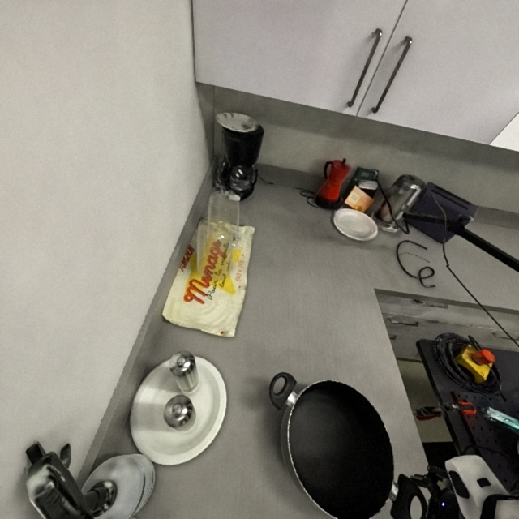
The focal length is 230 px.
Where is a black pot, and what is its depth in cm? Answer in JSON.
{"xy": [346, 466], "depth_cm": 55.8}
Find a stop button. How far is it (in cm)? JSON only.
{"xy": [474, 358], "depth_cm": 68.2}
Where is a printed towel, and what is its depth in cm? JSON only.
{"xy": [186, 293], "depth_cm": 78.1}
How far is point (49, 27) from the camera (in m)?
0.232
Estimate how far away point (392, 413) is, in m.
0.652
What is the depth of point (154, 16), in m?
0.423
